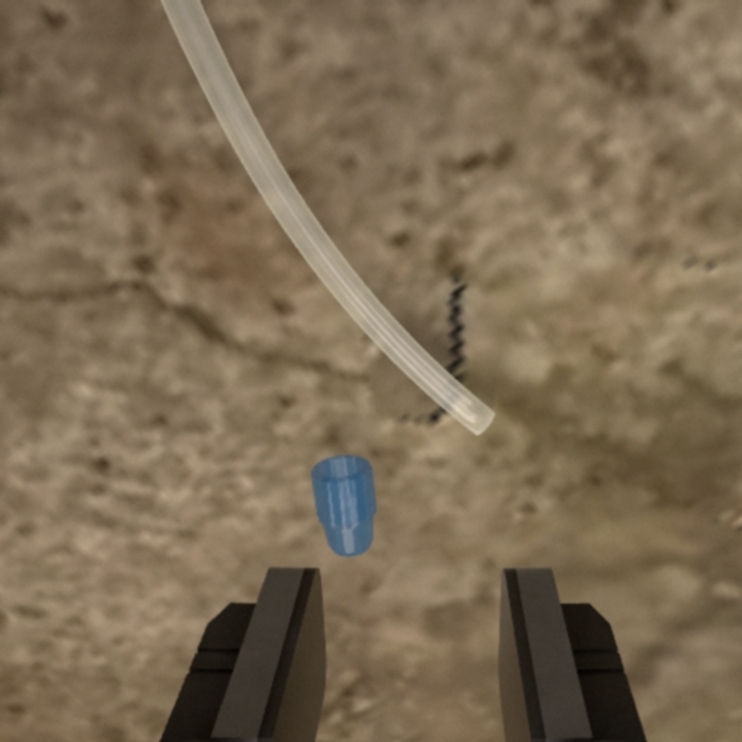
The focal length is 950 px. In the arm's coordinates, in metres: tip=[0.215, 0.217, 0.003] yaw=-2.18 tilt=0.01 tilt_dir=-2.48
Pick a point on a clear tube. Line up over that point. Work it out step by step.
Clear tube: pixel (369, 311)
Where the gripper would land: (416, 472)
Gap right in the picture ~ -0.008 m
Gap up in the picture ~ 0.034 m
Picture right, in the arm's axes = (cos(yaw), sin(yaw)) = (cos(-2.18), sin(-2.18)) = (-0.572, -0.820)
Picture up, in the arm's axes = (-sin(yaw), cos(yaw)) = (0.820, -0.572)
Move = gap right * picture right + gap up * picture up = -0.008 * (-0.572, -0.820) + 0.034 * (0.820, -0.572) = (0.032, -0.013) m
Target = tip + move = (0.215, 0.217) + (0.032, -0.013) = (0.247, 0.204) m
Distance to move = sqrt(0.032**2 + (-0.013)**2) = 0.035 m
Lined up before moving (within 0.02 m)? 0.035 >= 0.02, so no
